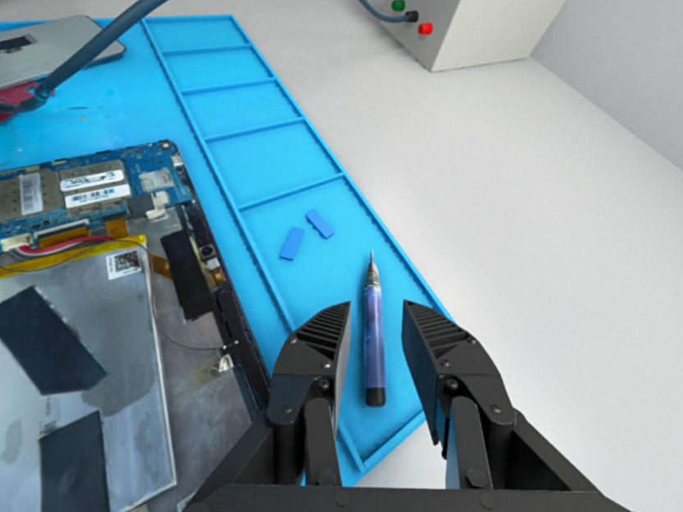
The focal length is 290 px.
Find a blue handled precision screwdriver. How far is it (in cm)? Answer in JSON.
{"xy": [371, 318], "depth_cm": 17.7}
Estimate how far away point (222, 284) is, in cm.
17.5
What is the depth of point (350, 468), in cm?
14.5
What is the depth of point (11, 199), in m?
0.171
